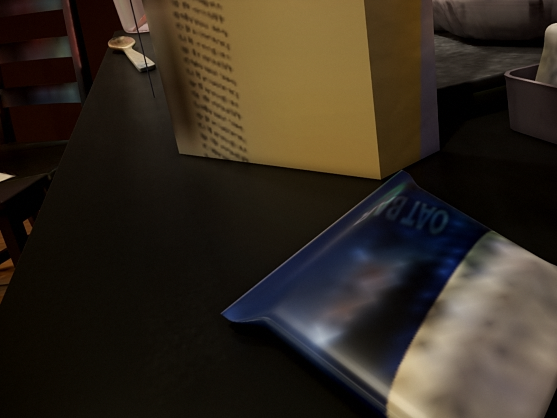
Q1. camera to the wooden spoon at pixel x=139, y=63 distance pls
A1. 88.0 centimetres

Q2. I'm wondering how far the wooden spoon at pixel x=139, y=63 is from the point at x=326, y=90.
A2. 57.5 centimetres

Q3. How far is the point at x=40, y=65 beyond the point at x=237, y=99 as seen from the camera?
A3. 212.1 centimetres

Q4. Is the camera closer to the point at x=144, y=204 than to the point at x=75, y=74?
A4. yes

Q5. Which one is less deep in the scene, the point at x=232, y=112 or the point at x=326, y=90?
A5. the point at x=326, y=90

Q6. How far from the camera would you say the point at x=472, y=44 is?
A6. 57.1 centimetres

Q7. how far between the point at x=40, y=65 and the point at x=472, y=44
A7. 233.4 centimetres

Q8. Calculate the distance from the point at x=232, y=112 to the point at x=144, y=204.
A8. 9.0 centimetres

